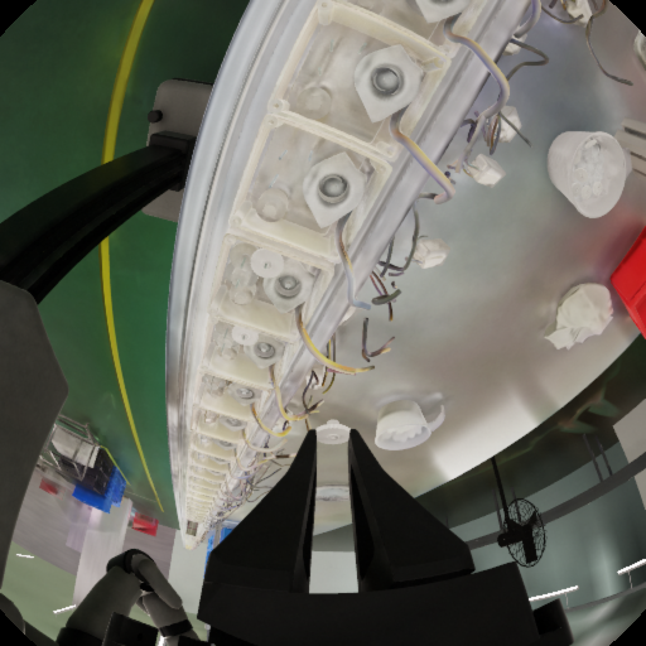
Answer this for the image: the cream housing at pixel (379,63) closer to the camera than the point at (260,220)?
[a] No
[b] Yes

b

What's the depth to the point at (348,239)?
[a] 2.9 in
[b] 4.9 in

b

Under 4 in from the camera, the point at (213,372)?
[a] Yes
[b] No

b

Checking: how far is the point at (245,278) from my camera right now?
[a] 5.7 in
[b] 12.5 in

a

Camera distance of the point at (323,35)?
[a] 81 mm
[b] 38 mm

a

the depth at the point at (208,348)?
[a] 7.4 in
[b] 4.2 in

a

